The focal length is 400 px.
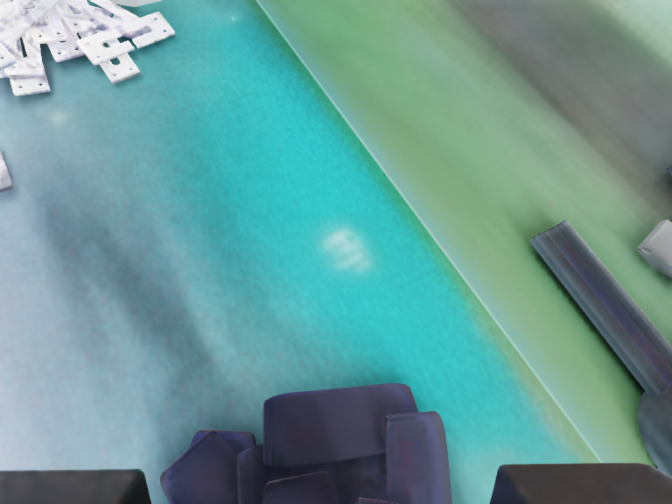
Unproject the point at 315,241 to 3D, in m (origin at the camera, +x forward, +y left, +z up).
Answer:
(0.217, 0.011, 0.006)

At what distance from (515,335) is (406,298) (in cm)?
6.0

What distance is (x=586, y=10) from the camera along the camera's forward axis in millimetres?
334

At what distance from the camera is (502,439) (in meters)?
0.18

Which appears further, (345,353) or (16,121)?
(16,121)

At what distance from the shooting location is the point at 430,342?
20.0 cm

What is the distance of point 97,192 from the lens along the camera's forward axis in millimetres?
215

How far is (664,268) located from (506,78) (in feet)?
0.53

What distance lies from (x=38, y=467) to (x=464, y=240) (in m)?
0.23

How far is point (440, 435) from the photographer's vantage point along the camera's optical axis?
6.46 inches

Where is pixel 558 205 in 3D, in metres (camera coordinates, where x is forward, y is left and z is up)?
(0.246, -0.138, 0.029)

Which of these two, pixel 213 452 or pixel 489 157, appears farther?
pixel 489 157

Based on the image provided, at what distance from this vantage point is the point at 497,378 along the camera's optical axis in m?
0.20

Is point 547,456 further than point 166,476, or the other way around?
point 547,456

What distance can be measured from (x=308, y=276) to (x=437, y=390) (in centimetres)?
8.5

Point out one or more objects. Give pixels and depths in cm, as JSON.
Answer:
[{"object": "white slotted plate", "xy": [118, 49], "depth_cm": 25.4}, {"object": "black bracket assembly", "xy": [640, 350], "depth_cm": 19.8}]

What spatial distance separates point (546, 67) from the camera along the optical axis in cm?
29.8

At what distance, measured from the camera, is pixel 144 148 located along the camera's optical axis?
23.1cm
